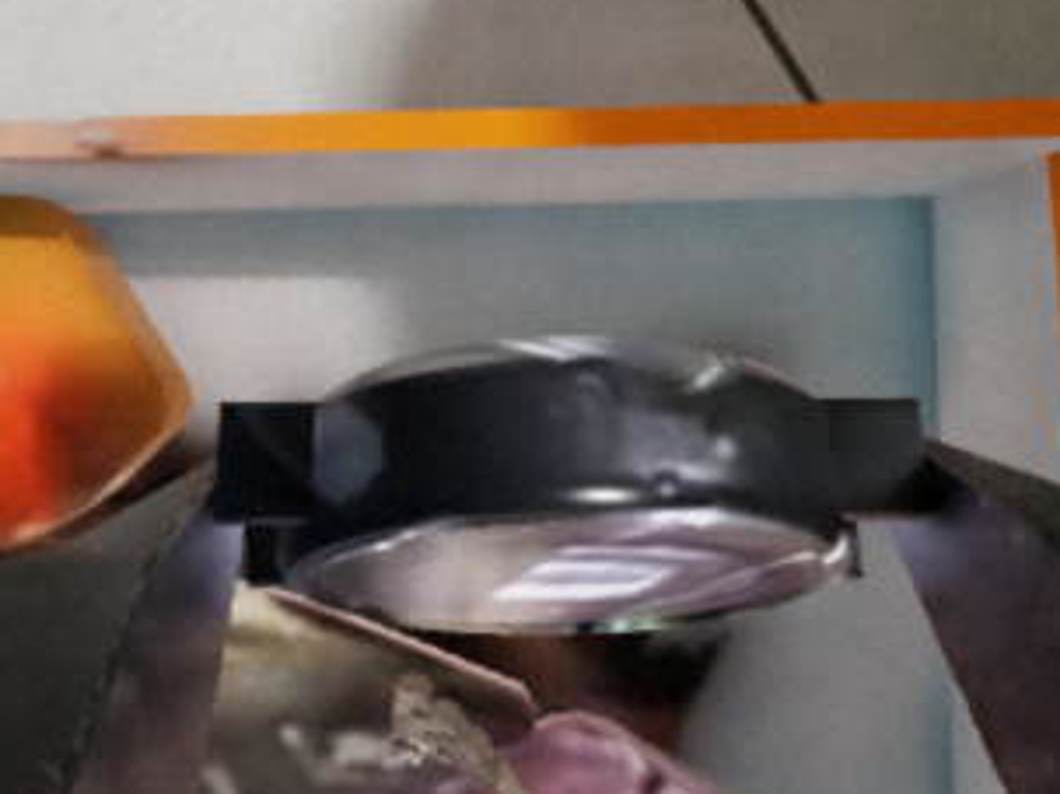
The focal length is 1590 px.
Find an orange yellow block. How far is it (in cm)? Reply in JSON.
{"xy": [26, 386], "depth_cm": 22.6}
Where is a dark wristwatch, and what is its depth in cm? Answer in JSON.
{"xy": [690, 470], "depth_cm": 10.9}
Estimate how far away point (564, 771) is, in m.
0.238
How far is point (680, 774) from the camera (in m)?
0.239
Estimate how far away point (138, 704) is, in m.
0.088
